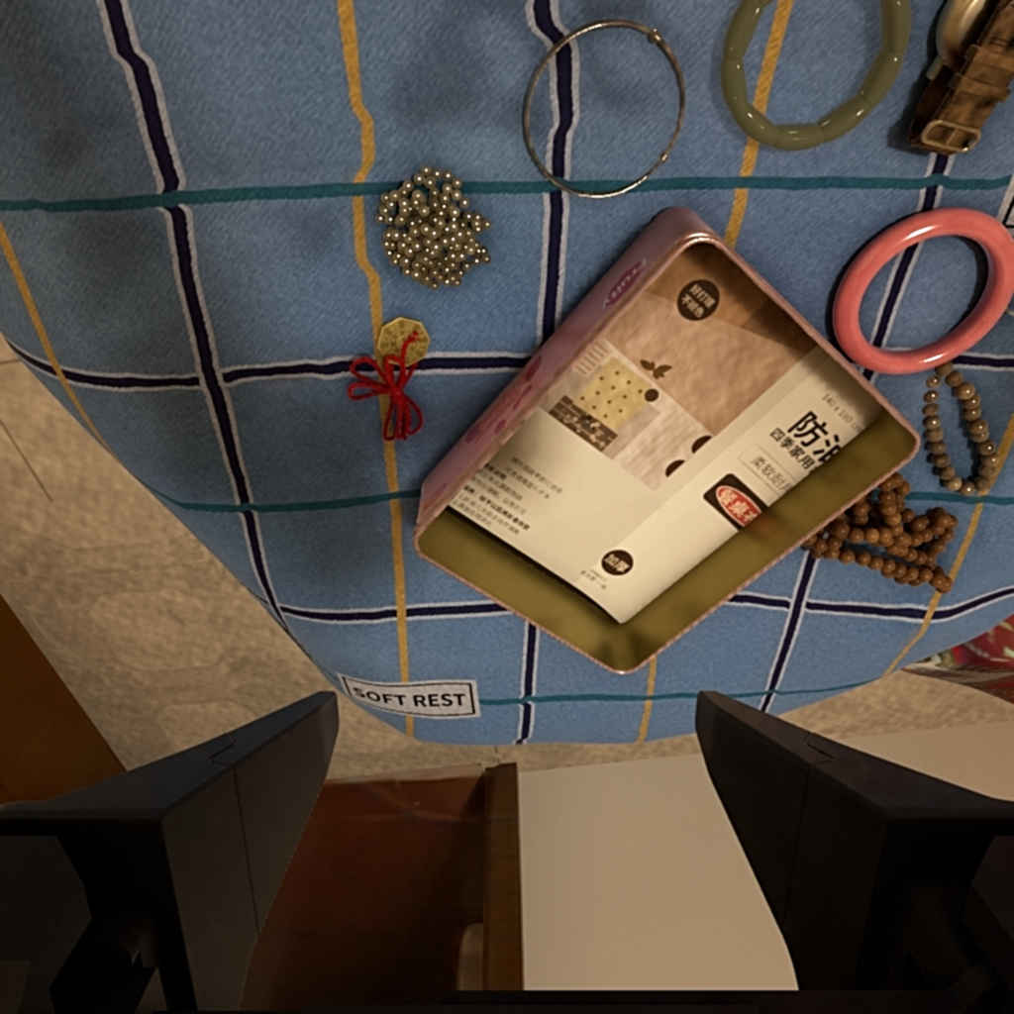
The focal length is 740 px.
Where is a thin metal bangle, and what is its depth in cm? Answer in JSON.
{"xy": [578, 31], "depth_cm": 27.0}
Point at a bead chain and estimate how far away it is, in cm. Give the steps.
Position in the image: (454, 225)
Edge pixels: (401, 187), (464, 275)
Apparent span = √((464 − 401)² + (275 − 187)²) = 108 px
True span ≈ 4.6 cm
Depth = focal length × true span ÷ apparent span = 740 × 4.6 ÷ 108 = 31.5 cm
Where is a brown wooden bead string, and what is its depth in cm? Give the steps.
Position in the image: (890, 513)
Edge pixels: (874, 570), (903, 476)
Apparent span = √((903 − 874)² + (570 − 476)²) = 98 px
True span ≈ 5.3 cm
Depth = focal length × true span ÷ apparent span = 740 × 5.3 ÷ 98 = 40.0 cm
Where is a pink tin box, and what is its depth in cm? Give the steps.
Position in the image: (845, 484)
Edge pixels: (531, 358), (757, 577)
Apparent span = √((757 − 531)² + (577 − 358)²) = 315 px
True span ≈ 16.4 cm
Depth = focal length × true span ÷ apparent span = 740 × 16.4 ÷ 315 = 38.5 cm
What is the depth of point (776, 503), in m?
0.40
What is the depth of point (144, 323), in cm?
33.5
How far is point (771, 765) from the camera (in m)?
0.14
